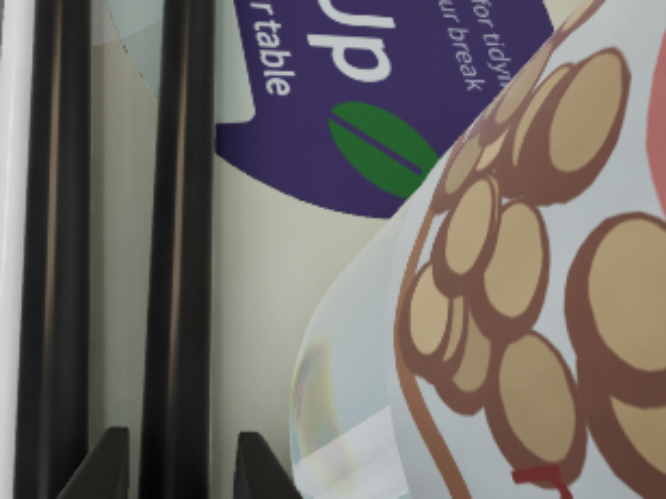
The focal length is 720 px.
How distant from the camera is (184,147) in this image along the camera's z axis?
0.424 feet

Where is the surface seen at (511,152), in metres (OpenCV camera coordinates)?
(0.016, -0.009, 0.072)

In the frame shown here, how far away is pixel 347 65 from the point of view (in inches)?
6.60

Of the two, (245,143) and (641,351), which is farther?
(245,143)

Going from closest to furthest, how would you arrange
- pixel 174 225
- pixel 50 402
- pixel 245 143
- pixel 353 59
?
pixel 50 402, pixel 174 225, pixel 245 143, pixel 353 59

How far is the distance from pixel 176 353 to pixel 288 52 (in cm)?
7.9

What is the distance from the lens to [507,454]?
0.067 m

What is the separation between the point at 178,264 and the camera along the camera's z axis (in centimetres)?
12.0

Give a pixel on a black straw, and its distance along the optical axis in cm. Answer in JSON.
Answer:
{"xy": [191, 147], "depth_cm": 13.0}

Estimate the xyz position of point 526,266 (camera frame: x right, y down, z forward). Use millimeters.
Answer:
(16, 1, 64)

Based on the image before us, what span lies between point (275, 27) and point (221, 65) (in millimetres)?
19

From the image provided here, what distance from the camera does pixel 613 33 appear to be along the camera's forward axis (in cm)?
6.2

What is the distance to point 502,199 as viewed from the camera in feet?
0.231

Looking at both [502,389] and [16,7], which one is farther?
[16,7]

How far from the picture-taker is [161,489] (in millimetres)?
106

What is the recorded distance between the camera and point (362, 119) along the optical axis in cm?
16.3
